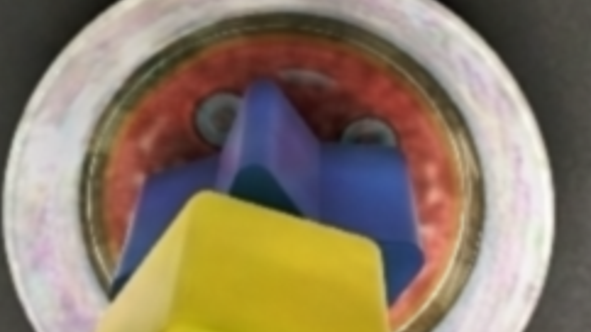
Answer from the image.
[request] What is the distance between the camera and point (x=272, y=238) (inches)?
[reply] 7.5 in
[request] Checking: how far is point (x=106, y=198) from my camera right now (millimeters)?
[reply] 243 mm
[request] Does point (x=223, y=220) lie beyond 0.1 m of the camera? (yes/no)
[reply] Yes
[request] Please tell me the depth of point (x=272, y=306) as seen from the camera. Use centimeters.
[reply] 17.2 cm
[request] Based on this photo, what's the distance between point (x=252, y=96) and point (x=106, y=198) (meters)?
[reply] 0.033 m
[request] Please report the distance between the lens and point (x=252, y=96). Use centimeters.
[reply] 22.8 cm
